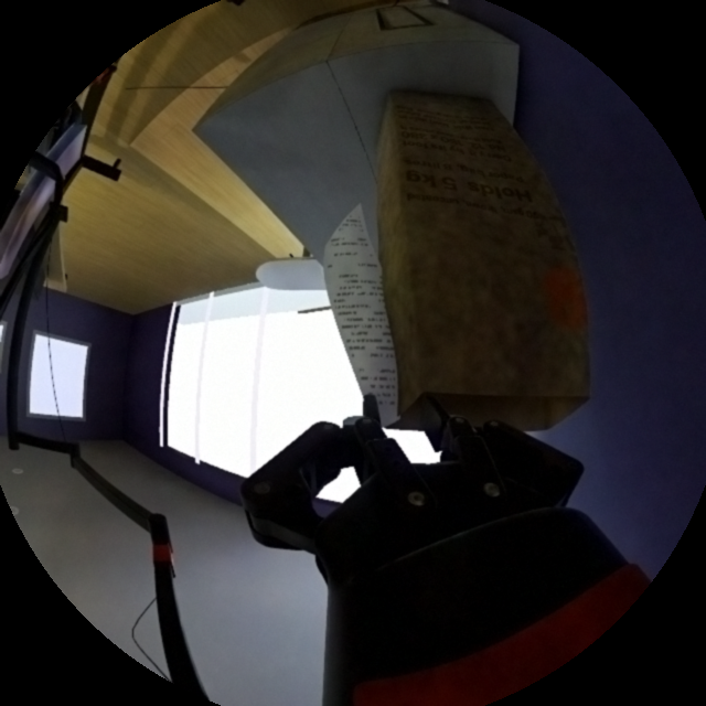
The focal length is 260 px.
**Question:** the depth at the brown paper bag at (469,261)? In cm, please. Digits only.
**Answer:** 15.1

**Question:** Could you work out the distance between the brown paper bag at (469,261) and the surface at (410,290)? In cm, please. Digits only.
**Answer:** 4.5

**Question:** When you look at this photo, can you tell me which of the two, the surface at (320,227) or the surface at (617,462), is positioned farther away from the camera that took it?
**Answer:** surface at (320,227)

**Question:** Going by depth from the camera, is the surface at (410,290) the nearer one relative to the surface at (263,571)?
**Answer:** yes

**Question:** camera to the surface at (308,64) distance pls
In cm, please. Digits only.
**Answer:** 17.2

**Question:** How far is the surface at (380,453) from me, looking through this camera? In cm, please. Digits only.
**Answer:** 8.8

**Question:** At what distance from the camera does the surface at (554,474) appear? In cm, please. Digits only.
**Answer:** 7.1

